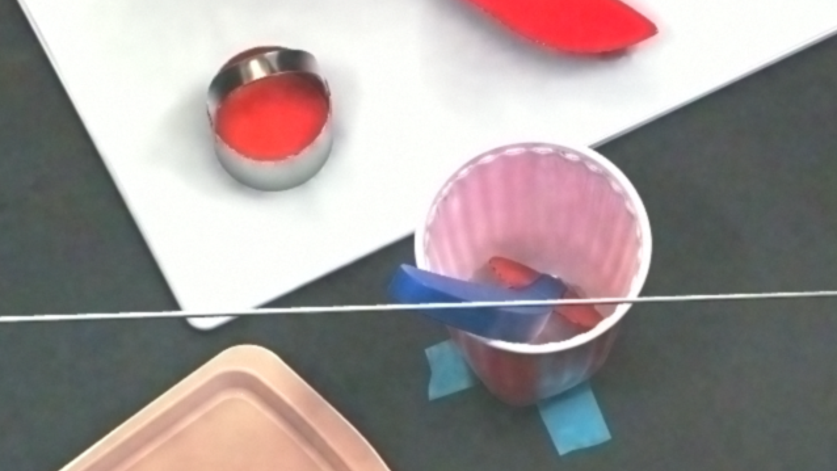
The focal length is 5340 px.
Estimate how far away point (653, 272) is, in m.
2.354
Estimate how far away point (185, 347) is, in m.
2.345
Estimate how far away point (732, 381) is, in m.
2.334
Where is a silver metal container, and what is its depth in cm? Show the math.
Pixel: (285, 176)
Edges: (270, 45), (270, 191)
Apparent size = 191 - 45 = 146 px
Real size ≈ 6.4 cm
Distance from the camera = focal length × real size / apparent size = 5340 × 6.4 / 146 = 234.1 cm
